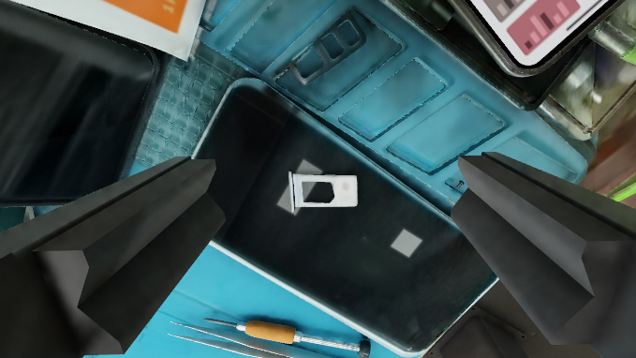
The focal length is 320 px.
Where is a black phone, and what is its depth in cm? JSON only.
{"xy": [373, 288], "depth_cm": 16.9}
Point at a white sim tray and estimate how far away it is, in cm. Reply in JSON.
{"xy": [347, 181], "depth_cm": 14.6}
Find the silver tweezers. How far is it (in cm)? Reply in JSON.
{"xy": [269, 350], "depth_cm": 18.7}
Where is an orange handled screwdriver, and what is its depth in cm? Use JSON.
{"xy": [289, 332], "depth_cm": 18.3}
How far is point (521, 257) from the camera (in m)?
0.070
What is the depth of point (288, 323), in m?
0.191
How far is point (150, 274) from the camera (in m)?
0.067
